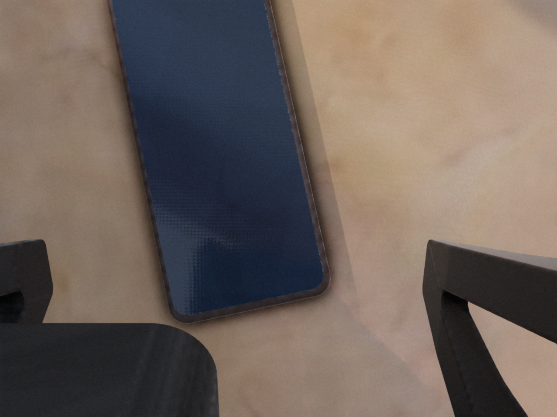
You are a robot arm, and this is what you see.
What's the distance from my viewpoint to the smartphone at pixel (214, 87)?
The depth is 26.9 centimetres.
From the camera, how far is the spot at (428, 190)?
The depth is 27.5 centimetres.
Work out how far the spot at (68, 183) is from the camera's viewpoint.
Around 27.9 centimetres.
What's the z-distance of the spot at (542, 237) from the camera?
Its depth is about 27.3 centimetres.
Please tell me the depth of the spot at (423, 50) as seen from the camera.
Depth: 27.9 centimetres.
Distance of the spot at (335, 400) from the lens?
The camera is 27.0 centimetres from the spot at (335, 400).
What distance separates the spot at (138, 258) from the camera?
I'd estimate 27.6 centimetres.
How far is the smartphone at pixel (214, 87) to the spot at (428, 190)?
approx 11.5 centimetres
